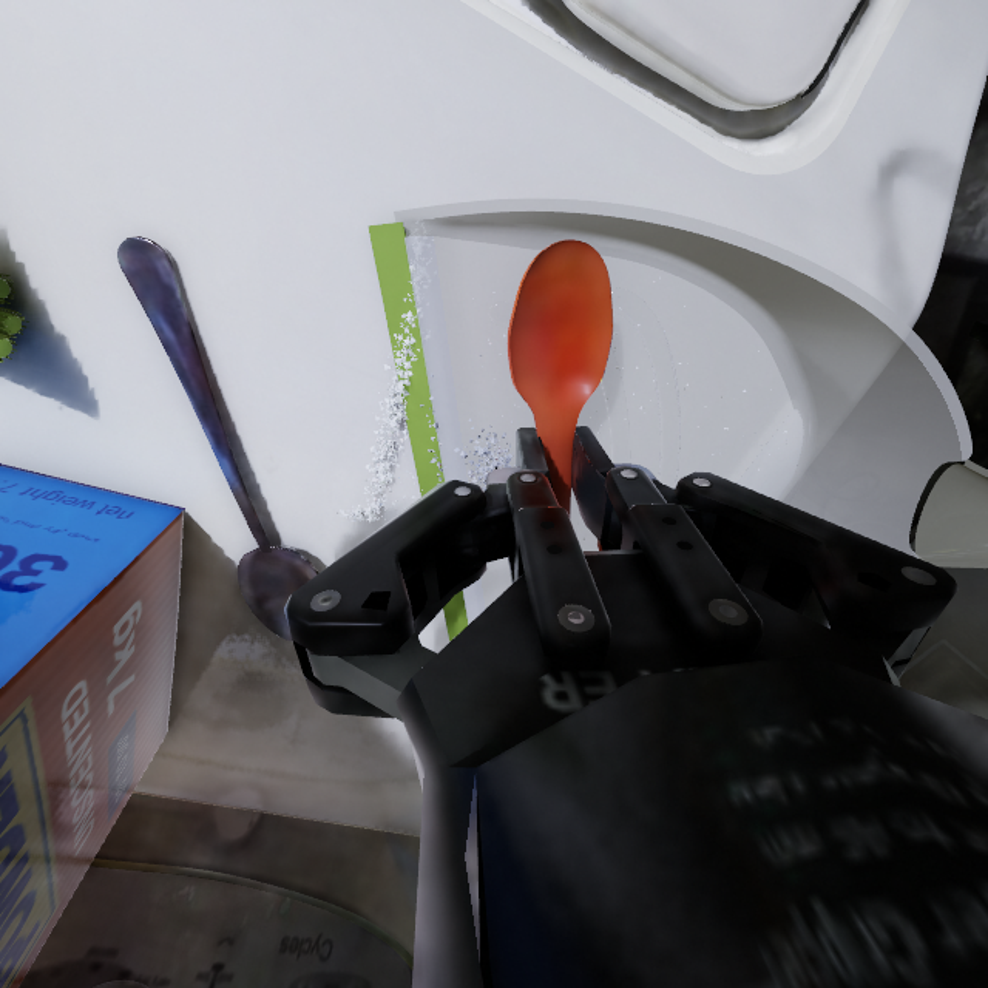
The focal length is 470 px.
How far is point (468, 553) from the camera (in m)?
0.13
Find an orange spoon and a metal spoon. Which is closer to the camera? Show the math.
Orange spoon: at (570, 337), depth ~ 15.2 cm
Metal spoon: at (267, 565), depth ~ 21.3 cm
Compare the depths: 15.2 < 21.3
Answer: orange spoon
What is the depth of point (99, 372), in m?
0.17
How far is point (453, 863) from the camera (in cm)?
5.2
